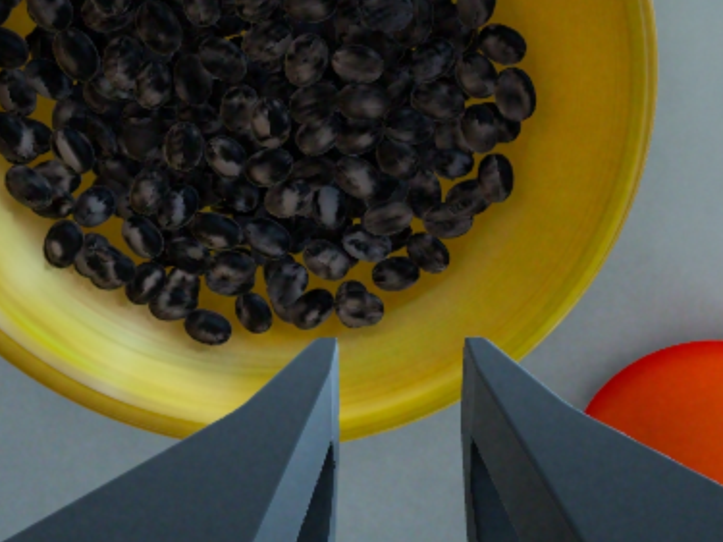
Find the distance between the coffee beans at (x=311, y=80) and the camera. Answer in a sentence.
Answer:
The depth of the coffee beans at (x=311, y=80) is 20.3 cm.
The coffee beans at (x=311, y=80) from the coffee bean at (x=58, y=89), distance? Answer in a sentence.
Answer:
The Euclidean distance from the coffee beans at (x=311, y=80) to the coffee bean at (x=58, y=89) measures 5.2 cm.
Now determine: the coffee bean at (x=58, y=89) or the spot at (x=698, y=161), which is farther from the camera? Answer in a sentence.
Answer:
Comparing the spot at (x=698, y=161) and the coffee bean at (x=58, y=89), the more distant object is the spot at (x=698, y=161).
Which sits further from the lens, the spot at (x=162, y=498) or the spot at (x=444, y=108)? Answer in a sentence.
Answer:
Depth comparison of the spot at (x=444, y=108) and the spot at (x=162, y=498): the farther is the spot at (x=444, y=108).
